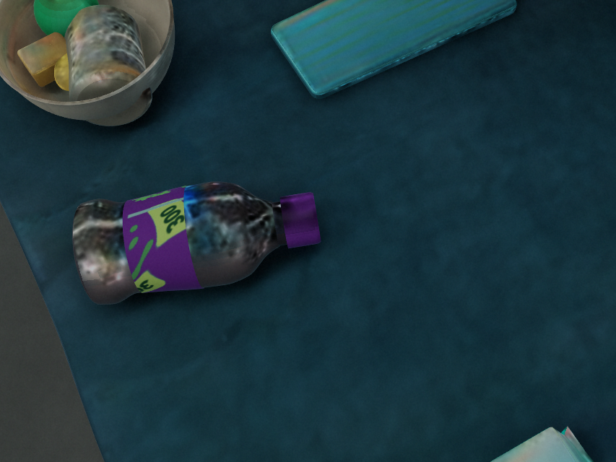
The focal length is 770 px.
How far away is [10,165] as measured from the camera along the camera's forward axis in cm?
50.5

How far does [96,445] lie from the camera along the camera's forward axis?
3.759ft

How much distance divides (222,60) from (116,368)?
216 mm

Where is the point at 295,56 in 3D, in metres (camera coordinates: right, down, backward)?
(-0.009, -0.116, -0.512)

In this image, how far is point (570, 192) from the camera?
47.3 cm

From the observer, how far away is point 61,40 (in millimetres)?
491

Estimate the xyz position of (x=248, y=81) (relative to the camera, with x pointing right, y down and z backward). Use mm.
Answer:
(-40, -100, -517)

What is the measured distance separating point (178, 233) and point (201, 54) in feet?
0.542

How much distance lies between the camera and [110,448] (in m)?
0.434

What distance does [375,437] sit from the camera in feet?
1.399

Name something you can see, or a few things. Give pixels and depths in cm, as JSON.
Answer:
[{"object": "purple-capped drink bottle", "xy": [136, 236], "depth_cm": 41.9}, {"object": "yellowish block", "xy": [33, 54], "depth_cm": 48.8}]

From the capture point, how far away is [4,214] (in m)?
1.296

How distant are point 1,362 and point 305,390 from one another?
906 mm

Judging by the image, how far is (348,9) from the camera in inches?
20.60

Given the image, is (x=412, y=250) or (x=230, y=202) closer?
(x=230, y=202)

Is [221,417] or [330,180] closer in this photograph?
[221,417]

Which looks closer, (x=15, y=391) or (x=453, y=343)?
(x=453, y=343)

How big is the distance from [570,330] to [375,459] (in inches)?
5.35
